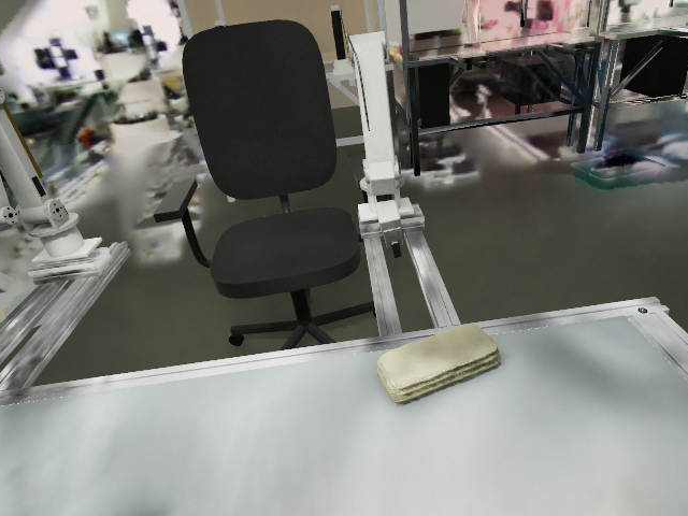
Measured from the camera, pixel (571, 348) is 51.0 cm away.
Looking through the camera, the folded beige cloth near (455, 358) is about 48.9 cm away.
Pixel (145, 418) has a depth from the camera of 52.0 cm.
